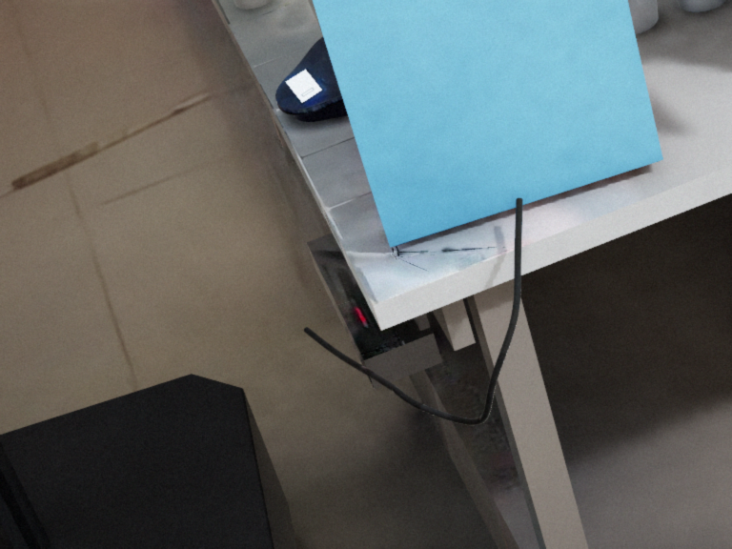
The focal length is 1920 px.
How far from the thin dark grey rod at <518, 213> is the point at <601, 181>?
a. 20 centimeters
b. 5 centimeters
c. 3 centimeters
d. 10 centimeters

d. 10 centimeters

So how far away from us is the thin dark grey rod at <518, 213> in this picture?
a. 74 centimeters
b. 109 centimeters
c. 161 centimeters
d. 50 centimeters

c. 161 centimeters

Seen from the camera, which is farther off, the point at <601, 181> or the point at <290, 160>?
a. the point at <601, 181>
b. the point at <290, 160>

b. the point at <290, 160>

